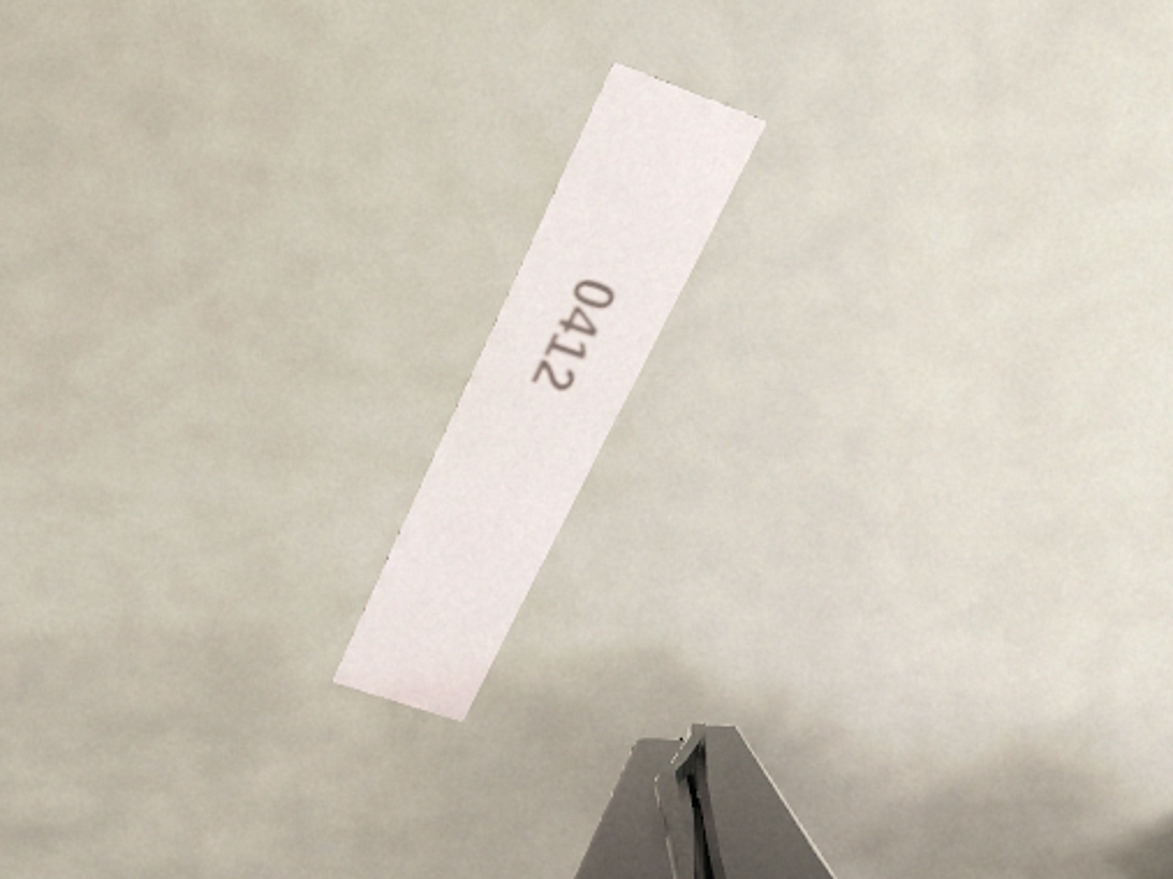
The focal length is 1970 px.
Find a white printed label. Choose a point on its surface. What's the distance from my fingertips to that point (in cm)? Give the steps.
Where the fingertips would meet: at (699, 826), depth ≈ 14.4 cm
White printed label: at (519, 475), depth ≈ 15.8 cm
Ahead = object depth - fingertip depth = 15.8 - 14.4 = 1.4 cm
Right of the fingertips ≈ -1.4 cm
Down from the fingertips ≈ -2.5 cm
Straight-line distance = sqrt(ahead^2 + right^2 + down^2) = sqrt(1.4^2 + (-1.4)^2 + (-2.5)^2) = 3.2 cm
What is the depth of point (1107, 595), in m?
0.17
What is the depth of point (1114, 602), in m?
0.17
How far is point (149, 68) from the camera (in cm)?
13.9
